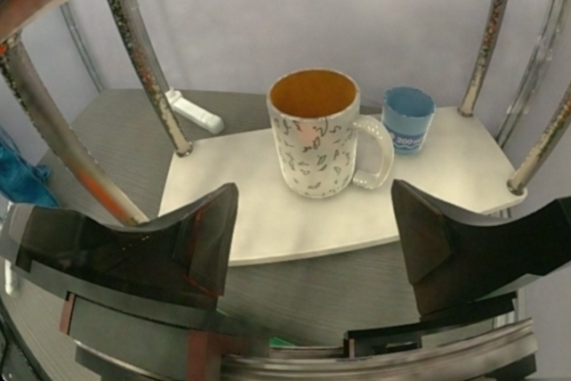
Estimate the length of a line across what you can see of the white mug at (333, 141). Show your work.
Actual size: about 13.5 cm
Edge pixels: (317, 68), (344, 187)
Apparent size = sqrt((344 - 317)^2 + (187 - 68)^2) = 122 px
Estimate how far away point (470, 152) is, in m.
0.336
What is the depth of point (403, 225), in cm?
12.6
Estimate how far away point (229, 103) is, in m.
0.557
